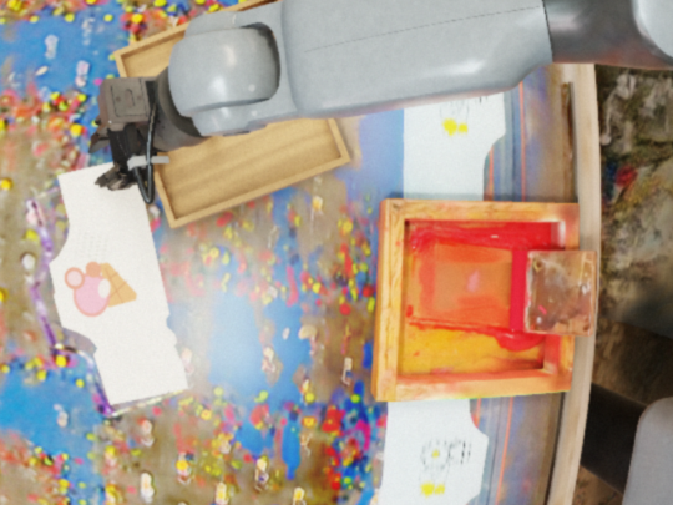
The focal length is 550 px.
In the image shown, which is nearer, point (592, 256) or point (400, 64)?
point (400, 64)

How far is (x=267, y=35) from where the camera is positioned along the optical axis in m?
0.397

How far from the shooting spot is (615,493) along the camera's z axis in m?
1.714

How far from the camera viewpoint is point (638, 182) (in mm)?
1638

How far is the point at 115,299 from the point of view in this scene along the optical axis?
65.5 centimetres

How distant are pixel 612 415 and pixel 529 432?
0.458 ft

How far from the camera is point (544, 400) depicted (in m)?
0.710

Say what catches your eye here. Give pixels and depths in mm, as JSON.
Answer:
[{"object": "paint-stained rectangular block", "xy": [560, 289], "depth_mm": 650}, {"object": "wooden tray", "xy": [198, 215], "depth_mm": 639}]

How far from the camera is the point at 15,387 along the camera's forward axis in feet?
2.116

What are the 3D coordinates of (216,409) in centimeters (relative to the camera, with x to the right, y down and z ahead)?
(-14.7, 20.1, 67.0)

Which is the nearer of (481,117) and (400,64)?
(400,64)

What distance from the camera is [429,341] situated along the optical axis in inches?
27.21

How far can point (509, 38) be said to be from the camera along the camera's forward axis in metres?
0.304

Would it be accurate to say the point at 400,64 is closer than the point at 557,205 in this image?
Yes

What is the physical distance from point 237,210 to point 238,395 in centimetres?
23.3

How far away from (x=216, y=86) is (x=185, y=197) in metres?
0.298

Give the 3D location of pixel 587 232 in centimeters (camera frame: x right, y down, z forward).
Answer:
(34.7, -1.8, 71.3)

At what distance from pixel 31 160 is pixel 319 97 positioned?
1.581 ft
